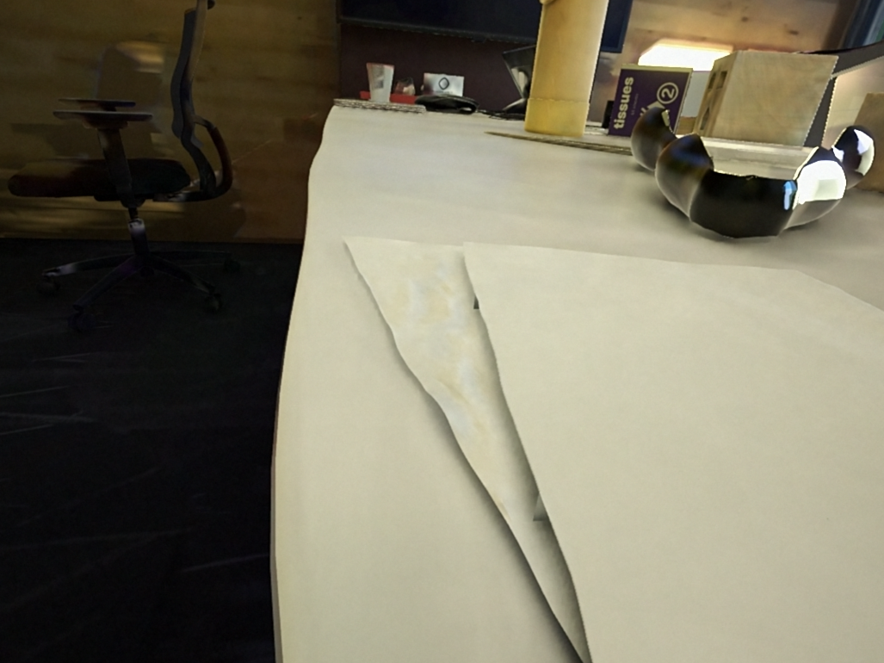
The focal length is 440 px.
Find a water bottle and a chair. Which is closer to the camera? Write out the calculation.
Water bottle: at (582, 19), depth ≈ 60.6 cm
Chair: at (52, 182), depth ≈ 131.4 cm
Depths: 60.6 < 131.4
Closer to the camera: water bottle
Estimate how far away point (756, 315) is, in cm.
7.7
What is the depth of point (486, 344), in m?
0.066
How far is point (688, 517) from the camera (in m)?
0.036
